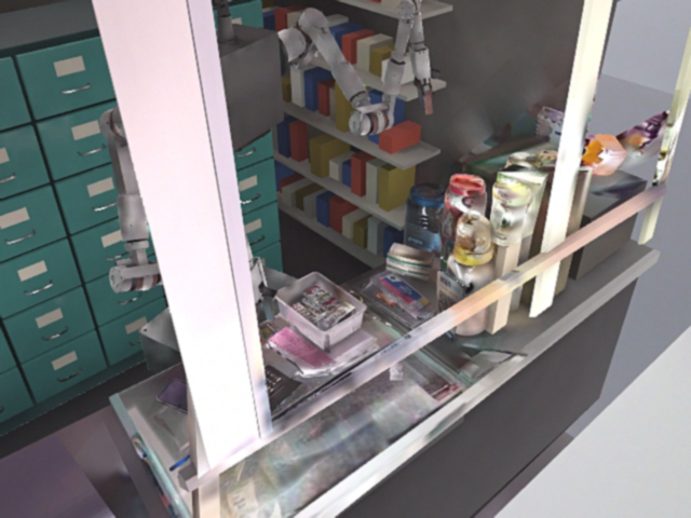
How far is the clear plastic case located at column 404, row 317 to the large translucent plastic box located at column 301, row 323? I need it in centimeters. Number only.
31

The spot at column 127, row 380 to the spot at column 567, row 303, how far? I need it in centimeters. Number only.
178

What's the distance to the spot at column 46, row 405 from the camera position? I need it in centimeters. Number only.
258

